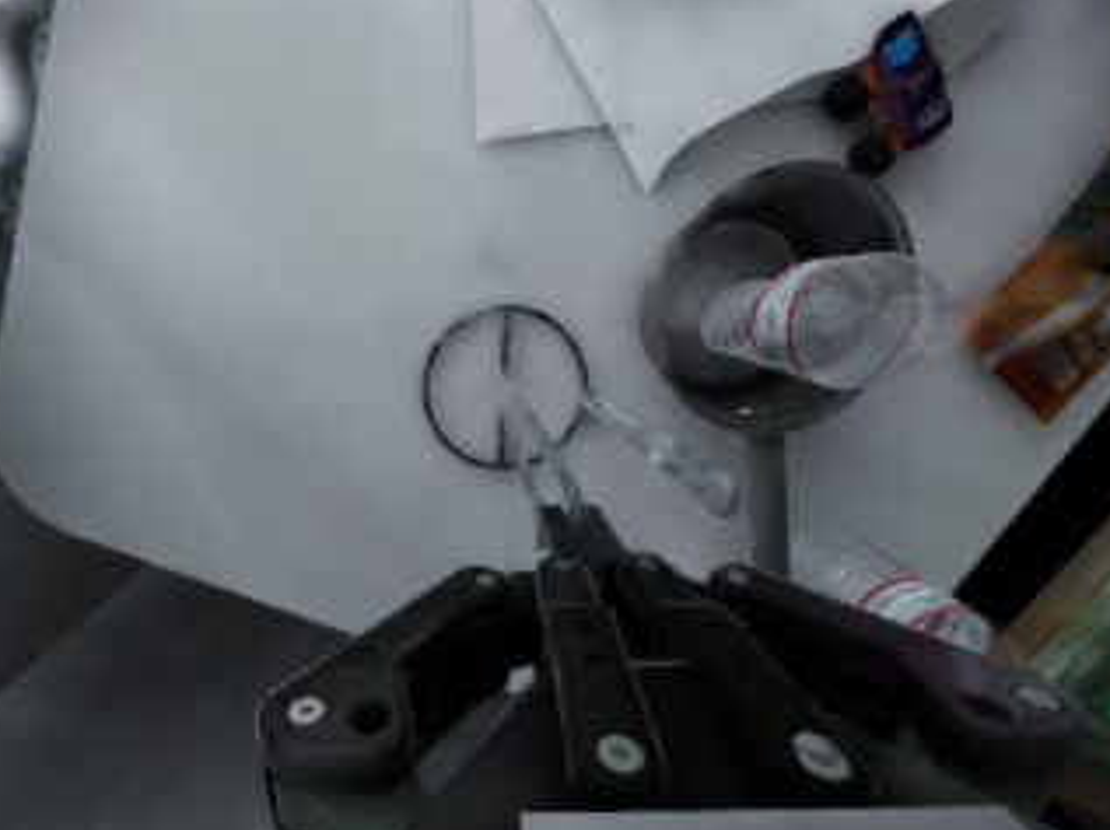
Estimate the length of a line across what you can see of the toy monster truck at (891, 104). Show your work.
Actual size ≈ 6.0 cm
Edge pixels: (865, 66), (921, 146)
Size in the image = √((921 - 865)² + (146 - 66)²) = 98 px
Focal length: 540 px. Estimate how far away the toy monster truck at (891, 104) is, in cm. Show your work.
Depth = focal length · actual size / size in the image = 540 · 6.0 / 98 = 33.1 cm
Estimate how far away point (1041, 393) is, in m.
0.404
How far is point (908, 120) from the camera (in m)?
0.327
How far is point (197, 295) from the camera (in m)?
0.388
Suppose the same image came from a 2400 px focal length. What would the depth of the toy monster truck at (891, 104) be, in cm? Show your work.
Depth = focal length · actual size / size in the image = 2400 · 6.0 / 98 = 146.9 cm
